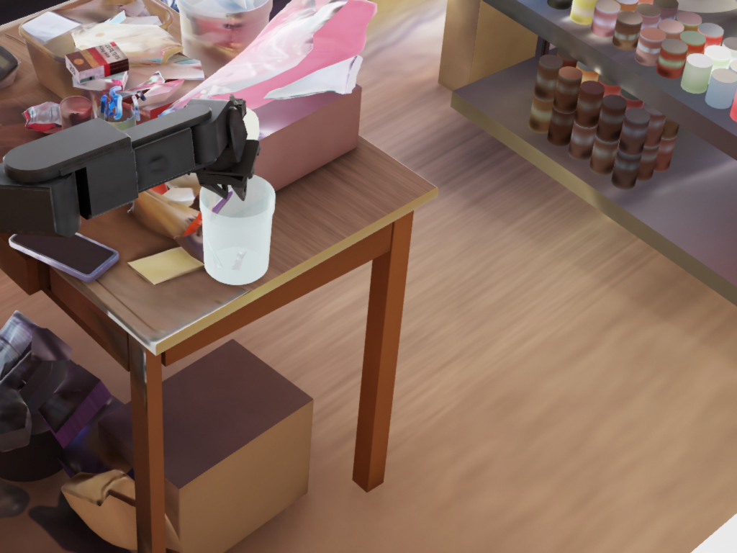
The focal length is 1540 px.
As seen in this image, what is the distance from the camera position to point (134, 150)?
204.7cm

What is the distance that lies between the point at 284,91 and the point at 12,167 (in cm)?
60.2

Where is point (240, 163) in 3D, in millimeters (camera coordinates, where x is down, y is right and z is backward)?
(-167, -188, -2270)

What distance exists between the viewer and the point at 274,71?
95.92 inches

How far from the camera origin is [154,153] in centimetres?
209.2

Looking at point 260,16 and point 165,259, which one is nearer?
point 165,259

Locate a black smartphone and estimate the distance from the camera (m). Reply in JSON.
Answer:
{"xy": [79, 255], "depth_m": 2.430}

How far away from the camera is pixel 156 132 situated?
2093 mm

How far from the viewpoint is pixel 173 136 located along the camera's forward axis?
82.84 inches

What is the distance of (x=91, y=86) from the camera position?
100.67 inches

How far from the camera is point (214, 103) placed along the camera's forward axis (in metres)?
2.20

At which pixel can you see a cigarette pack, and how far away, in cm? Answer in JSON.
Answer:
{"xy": [86, 68], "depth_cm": 252.5}

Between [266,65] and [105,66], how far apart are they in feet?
0.94

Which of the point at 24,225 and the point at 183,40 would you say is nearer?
the point at 24,225

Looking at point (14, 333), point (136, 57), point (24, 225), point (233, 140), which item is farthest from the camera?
point (14, 333)

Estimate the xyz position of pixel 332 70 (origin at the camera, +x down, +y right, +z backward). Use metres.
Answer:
(-0.323, -0.057, -2.419)

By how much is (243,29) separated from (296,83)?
257 millimetres

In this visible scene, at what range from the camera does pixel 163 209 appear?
245.2 cm

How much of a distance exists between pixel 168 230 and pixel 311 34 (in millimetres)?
389
